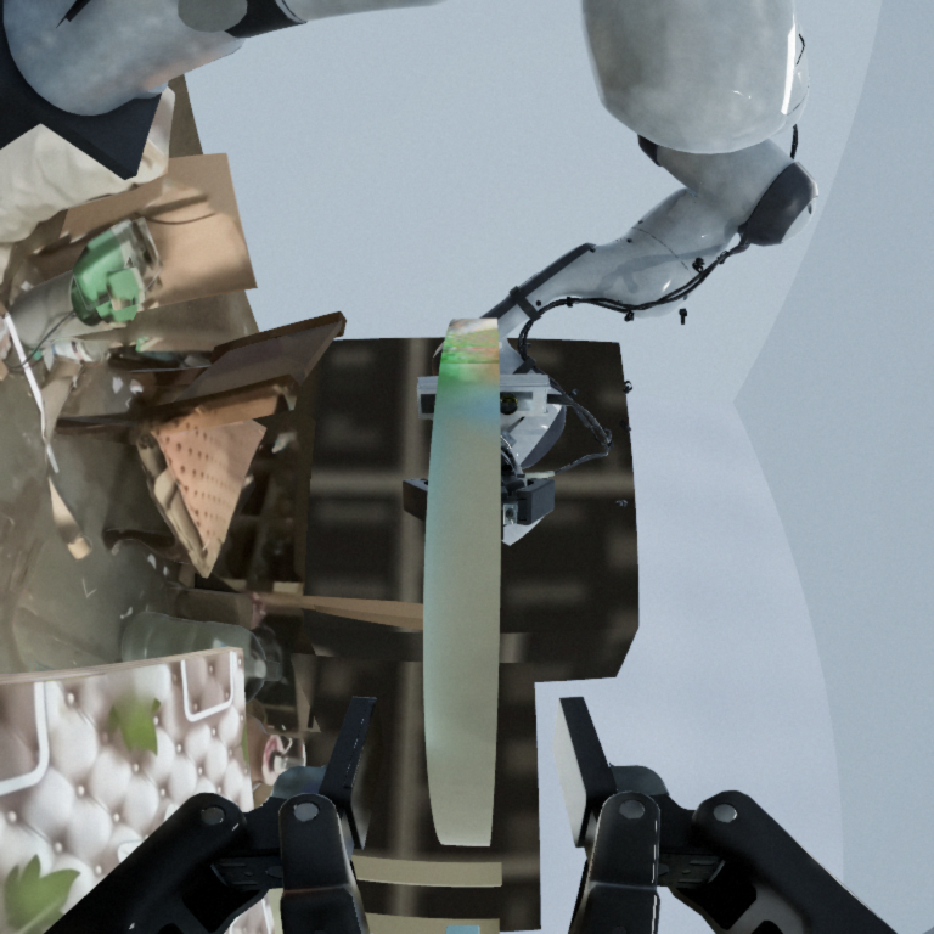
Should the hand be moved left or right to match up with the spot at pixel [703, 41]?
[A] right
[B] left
[A]

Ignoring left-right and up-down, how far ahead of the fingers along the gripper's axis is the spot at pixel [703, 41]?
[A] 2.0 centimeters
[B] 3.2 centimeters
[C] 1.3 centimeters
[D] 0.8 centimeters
[B]

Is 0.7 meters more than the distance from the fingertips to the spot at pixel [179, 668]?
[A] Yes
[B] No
[A]

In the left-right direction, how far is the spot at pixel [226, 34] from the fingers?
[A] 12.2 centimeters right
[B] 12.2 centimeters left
[B]

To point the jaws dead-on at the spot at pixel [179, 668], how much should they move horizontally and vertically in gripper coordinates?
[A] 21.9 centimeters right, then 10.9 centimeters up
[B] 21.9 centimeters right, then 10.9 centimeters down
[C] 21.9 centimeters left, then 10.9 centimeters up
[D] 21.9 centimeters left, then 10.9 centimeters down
[D]

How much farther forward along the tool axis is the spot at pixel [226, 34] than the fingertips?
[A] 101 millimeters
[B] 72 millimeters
[B]

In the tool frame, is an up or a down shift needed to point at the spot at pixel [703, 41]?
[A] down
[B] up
[B]

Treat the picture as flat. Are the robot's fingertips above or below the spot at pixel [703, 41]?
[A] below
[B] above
[A]

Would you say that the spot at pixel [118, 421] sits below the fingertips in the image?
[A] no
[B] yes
[A]

